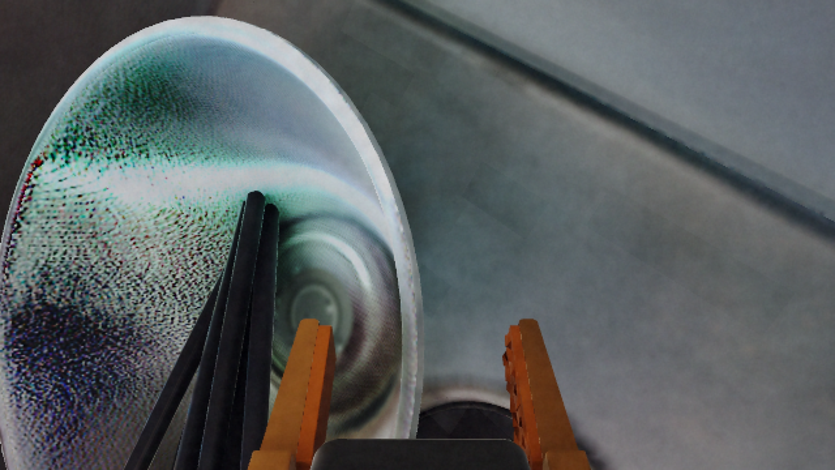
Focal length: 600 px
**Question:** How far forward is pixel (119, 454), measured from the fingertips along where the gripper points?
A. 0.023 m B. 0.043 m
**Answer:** B. 0.043 m

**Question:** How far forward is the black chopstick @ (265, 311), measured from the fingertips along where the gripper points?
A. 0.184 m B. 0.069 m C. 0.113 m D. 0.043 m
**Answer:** B. 0.069 m

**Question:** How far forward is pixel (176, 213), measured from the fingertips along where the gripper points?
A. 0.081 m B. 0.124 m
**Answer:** B. 0.124 m

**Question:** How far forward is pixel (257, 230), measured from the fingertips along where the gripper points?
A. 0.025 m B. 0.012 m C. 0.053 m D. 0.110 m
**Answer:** D. 0.110 m

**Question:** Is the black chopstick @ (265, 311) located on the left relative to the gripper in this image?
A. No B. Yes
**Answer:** B. Yes

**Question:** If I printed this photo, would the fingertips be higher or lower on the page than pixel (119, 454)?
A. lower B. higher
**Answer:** B. higher

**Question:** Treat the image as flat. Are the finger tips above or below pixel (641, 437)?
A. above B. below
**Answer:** A. above

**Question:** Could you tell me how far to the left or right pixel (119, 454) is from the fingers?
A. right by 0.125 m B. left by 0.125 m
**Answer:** B. left by 0.125 m

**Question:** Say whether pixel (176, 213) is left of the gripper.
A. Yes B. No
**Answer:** A. Yes

